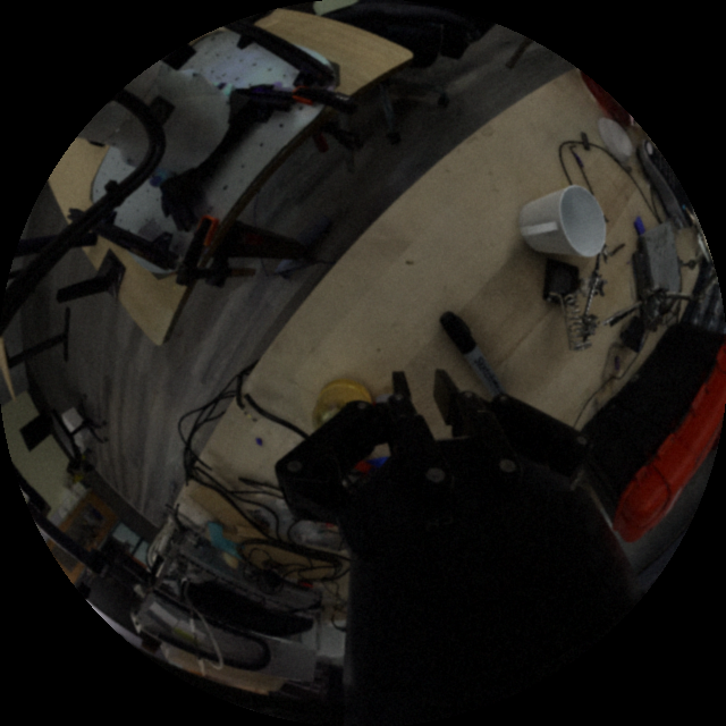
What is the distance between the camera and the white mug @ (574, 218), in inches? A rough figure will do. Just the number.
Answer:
7
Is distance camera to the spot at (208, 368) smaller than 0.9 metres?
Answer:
no
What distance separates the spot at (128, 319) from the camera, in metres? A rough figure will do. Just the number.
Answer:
1.18
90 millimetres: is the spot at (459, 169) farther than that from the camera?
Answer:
yes
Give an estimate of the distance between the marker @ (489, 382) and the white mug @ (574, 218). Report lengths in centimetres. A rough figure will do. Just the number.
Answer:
23
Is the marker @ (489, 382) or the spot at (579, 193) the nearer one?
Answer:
spot at (579, 193)
